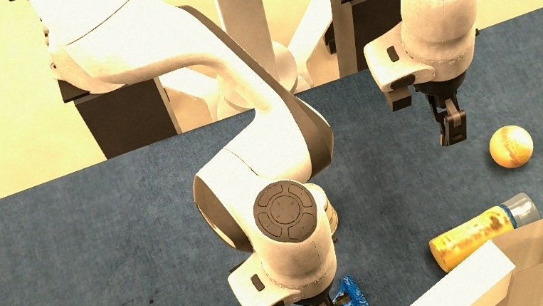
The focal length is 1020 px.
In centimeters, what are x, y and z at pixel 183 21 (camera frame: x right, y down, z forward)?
(-9.5, -14.3, 110.9)

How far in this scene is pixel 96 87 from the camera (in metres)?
1.710

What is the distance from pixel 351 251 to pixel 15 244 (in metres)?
0.532

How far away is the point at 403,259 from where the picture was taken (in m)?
1.522

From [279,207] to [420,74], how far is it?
260mm

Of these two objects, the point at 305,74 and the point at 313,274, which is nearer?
the point at 313,274

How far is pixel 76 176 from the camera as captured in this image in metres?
1.656

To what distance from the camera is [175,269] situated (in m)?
1.561

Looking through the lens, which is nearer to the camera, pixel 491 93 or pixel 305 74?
pixel 491 93

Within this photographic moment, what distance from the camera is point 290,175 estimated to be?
117.1 centimetres

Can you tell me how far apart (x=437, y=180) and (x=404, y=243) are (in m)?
0.117

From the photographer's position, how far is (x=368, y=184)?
158.5 centimetres

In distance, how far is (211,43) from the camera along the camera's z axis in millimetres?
1125

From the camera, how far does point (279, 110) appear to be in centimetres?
117.1

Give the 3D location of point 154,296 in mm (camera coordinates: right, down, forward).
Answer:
(-178, 217, 1546)

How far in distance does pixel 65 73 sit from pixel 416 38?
0.738m

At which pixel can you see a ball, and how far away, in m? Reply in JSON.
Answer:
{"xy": [518, 152], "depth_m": 1.517}

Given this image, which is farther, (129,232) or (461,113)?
(129,232)
